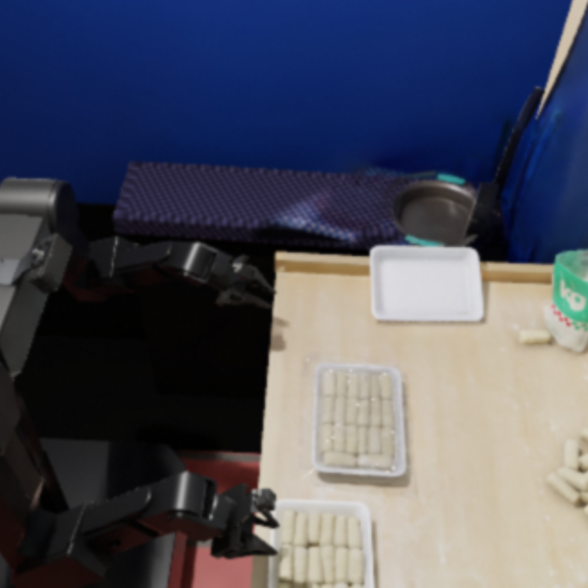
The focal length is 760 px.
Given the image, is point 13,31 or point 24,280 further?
point 13,31

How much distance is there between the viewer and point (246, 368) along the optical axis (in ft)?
7.747

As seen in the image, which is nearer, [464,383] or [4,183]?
[4,183]

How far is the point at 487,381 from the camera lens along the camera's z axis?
1.554 m

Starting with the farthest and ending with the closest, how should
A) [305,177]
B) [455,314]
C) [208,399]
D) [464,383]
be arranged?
[208,399] → [305,177] → [455,314] → [464,383]

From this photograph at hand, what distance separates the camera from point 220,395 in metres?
2.477

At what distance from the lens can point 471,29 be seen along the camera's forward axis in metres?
1.730

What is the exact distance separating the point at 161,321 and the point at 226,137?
57.5 cm

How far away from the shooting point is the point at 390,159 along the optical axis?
201.7 centimetres

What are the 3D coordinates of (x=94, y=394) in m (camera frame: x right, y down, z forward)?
(-0.645, 0.324, 2.480)

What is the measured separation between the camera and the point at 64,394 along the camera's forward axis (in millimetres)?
2477

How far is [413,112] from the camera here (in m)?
1.904

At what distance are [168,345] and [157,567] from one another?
2.164ft

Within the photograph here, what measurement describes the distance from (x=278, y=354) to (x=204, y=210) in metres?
0.524

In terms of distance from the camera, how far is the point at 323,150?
2.004 m

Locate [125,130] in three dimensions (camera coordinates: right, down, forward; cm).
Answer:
(-44.1, -42.7, 198.5)

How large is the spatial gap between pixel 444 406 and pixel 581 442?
0.264 metres
